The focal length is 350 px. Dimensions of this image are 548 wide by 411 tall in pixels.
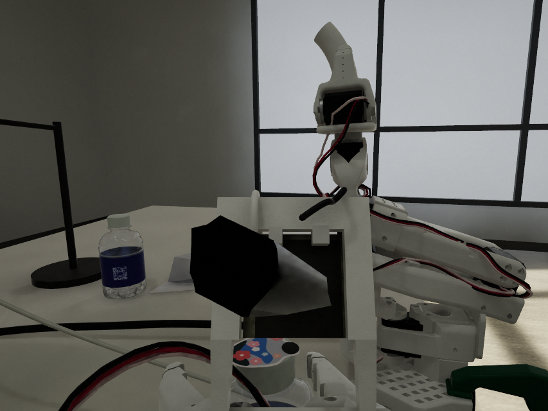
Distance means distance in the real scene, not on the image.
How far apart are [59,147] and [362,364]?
0.621 meters

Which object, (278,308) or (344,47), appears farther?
(344,47)

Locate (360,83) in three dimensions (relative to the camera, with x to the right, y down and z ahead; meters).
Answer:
(0.067, -0.095, 0.269)

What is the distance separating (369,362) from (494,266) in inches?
8.46

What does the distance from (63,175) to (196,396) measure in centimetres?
55.6

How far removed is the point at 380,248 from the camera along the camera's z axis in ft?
1.083

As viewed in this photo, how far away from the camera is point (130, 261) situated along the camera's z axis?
508mm

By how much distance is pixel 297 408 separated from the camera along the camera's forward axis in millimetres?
105

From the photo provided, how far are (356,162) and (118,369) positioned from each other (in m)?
0.224

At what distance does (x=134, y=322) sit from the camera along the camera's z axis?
1.327 ft

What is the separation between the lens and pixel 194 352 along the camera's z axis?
0.124m

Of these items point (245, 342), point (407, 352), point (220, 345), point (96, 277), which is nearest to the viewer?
point (220, 345)

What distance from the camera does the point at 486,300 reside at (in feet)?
0.906

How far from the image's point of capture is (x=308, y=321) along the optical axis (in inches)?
4.07

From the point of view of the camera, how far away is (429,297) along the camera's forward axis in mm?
279

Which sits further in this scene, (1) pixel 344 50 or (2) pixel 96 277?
(2) pixel 96 277

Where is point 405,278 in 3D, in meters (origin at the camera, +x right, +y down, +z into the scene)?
(0.106, 0.059, 0.278)
